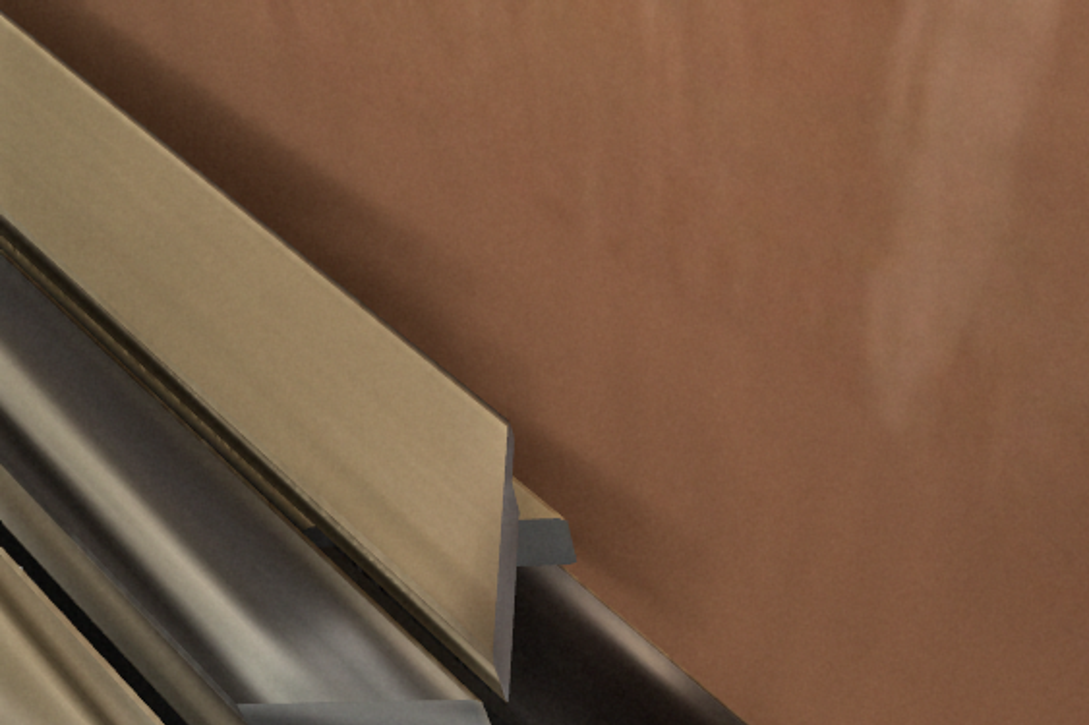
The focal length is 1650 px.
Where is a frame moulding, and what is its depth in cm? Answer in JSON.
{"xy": [387, 503], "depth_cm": 22.4}
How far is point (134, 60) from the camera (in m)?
0.299
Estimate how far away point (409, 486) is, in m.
0.225
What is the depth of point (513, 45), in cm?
21.3
